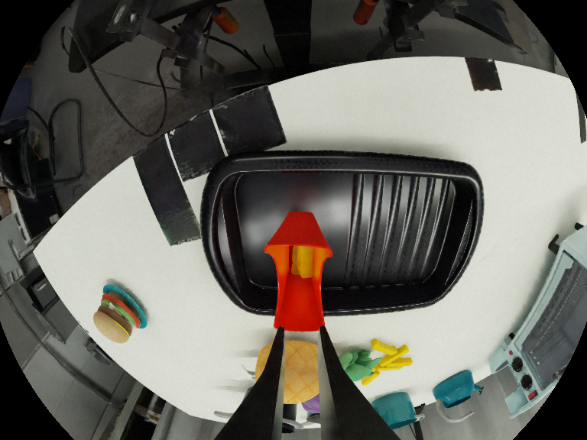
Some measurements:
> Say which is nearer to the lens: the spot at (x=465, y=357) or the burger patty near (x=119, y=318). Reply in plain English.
The closer one is the burger patty near (x=119, y=318).
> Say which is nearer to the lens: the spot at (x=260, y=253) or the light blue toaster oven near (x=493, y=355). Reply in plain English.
The closer one is the spot at (x=260, y=253).
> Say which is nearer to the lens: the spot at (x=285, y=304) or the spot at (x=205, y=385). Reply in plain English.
The closer one is the spot at (x=285, y=304).
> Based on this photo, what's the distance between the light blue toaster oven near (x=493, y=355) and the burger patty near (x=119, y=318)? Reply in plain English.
80.5 cm
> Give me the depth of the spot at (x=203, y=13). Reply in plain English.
15.2 cm.
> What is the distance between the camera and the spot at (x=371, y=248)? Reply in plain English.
About 18.8 cm from the camera.
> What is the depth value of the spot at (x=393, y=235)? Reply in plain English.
I'd say 18.3 cm.
